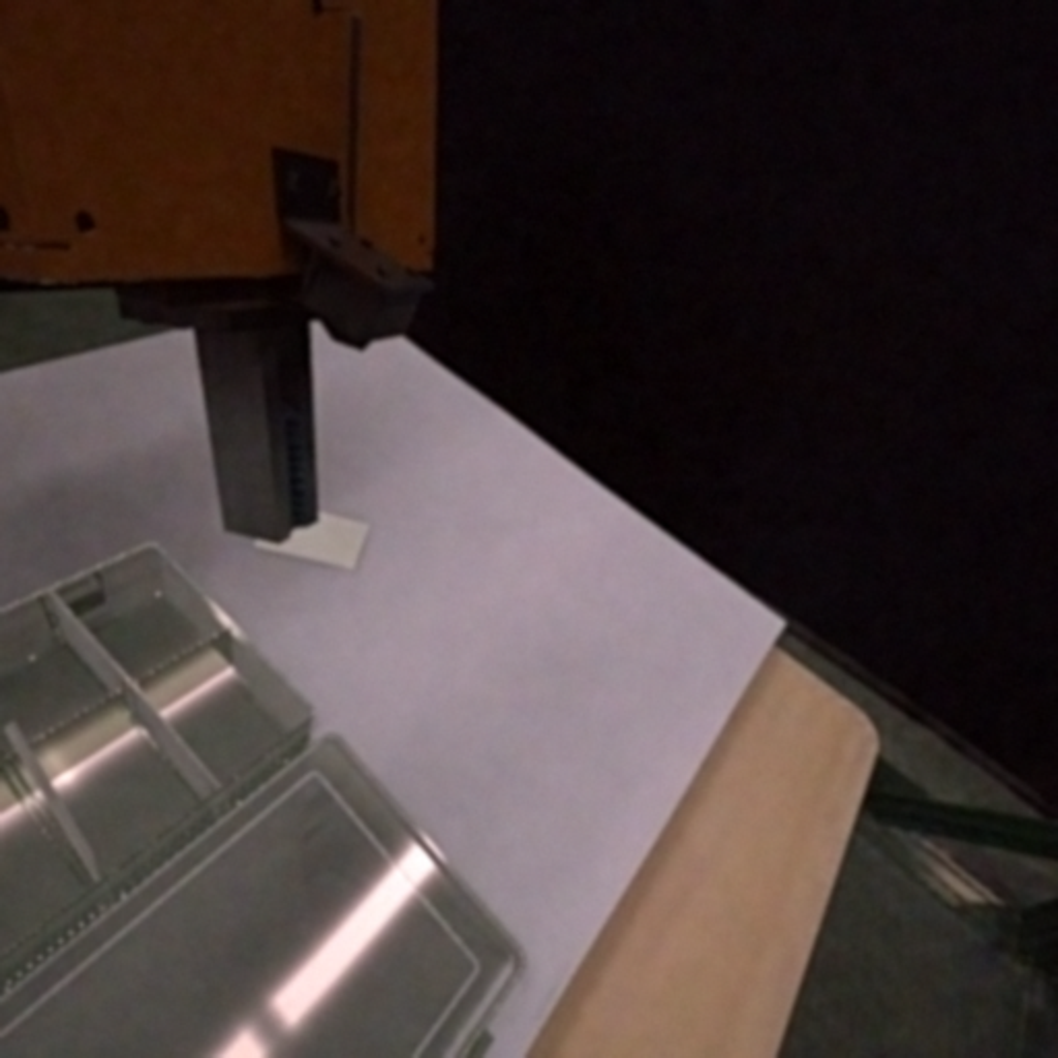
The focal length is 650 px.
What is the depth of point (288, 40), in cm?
16.3
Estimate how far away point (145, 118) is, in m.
0.132
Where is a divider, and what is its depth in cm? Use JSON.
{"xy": [40, 782], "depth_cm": 22.2}
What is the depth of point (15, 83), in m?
0.109
